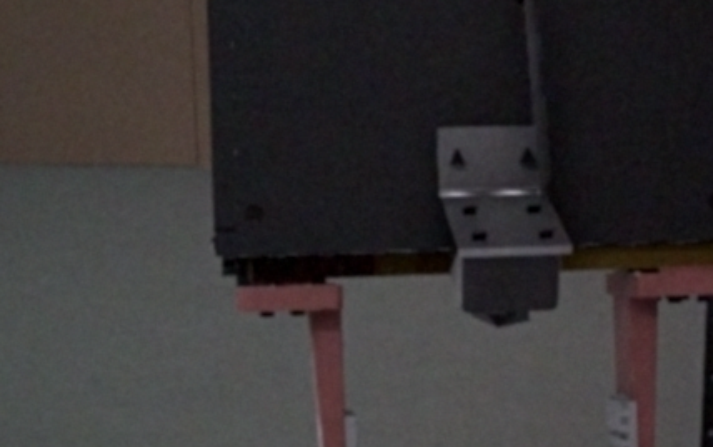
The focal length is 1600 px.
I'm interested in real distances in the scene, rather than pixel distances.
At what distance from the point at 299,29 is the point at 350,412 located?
0.332 feet

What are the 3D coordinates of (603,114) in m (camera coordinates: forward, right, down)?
(0.409, 0.064, -0.028)

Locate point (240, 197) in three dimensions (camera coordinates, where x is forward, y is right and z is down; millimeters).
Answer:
(402, -28, -6)

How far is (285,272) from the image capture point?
0.420 meters

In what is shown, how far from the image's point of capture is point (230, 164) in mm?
402

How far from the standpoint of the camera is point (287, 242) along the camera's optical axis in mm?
402

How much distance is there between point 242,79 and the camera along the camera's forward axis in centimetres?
40.2

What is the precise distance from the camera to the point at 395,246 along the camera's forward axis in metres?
0.404

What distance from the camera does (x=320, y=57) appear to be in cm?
40.4

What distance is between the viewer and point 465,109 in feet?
1.333

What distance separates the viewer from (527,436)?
7.568ft

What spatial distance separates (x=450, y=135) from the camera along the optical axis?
1.325ft

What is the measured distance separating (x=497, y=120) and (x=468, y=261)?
0.158 feet

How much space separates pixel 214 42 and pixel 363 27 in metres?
0.037

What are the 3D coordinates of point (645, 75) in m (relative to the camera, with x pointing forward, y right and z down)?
(0.410, 0.075, -0.038)
